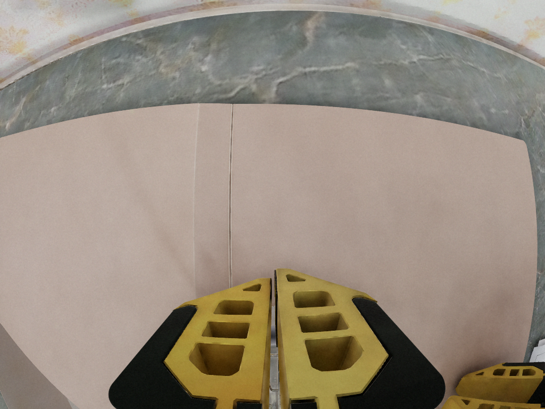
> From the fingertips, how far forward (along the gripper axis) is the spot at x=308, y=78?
About 9.7 cm along the axis.
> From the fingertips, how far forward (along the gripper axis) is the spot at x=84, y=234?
About 3.0 cm along the axis.
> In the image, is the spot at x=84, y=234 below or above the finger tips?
In the image, the spot at x=84, y=234 is above the finger tips.
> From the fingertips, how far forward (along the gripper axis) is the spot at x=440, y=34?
About 13.3 cm along the axis.
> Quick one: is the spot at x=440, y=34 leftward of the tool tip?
no
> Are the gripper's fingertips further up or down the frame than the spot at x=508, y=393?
The gripper's fingertips are further up in the frame.
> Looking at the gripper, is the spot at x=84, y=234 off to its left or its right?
The spot at x=84, y=234? left.
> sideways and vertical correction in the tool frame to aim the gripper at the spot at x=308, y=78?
You'd move 2.5 cm to the right and 7.0 cm up.
